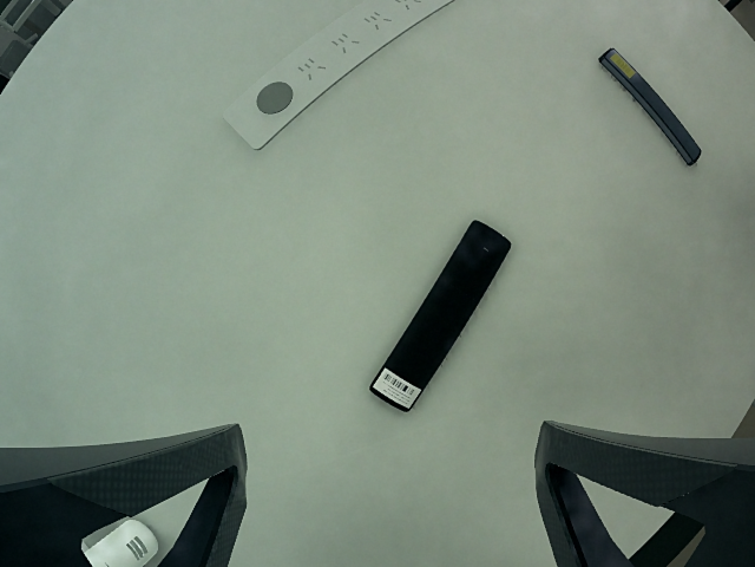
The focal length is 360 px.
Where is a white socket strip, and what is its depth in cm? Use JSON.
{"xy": [363, 40], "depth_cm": 27.3}
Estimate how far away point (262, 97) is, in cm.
27.4
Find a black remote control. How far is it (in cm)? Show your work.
Pixel: (441, 311)
Edges: (388, 403), (495, 230)
Size in pixels = √((495 − 388)² + (403 − 230)²) = 203 px
True size ≈ 14.7 cm
Depth = focal length × true size ÷ size in pixels = 360 × 14.7 ÷ 203 = 26.1 cm
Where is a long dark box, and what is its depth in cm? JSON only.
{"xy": [615, 64], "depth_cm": 24.8}
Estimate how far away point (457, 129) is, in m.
0.266
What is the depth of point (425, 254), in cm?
26.3
